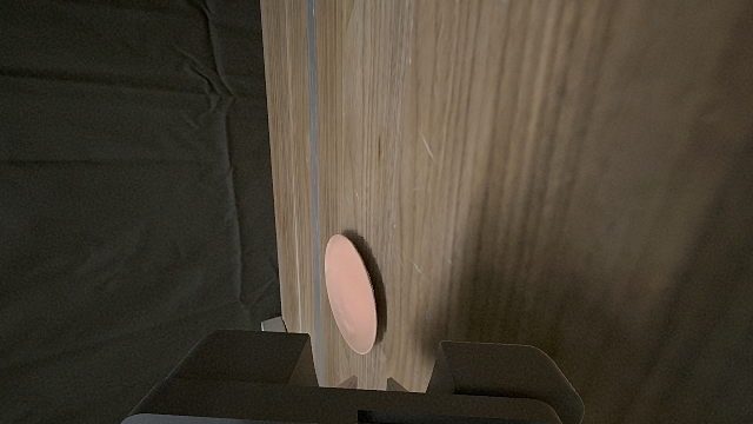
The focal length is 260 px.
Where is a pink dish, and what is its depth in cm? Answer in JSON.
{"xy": [339, 258], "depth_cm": 24.5}
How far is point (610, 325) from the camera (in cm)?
7.7
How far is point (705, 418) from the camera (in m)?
0.063
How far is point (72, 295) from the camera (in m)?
0.396
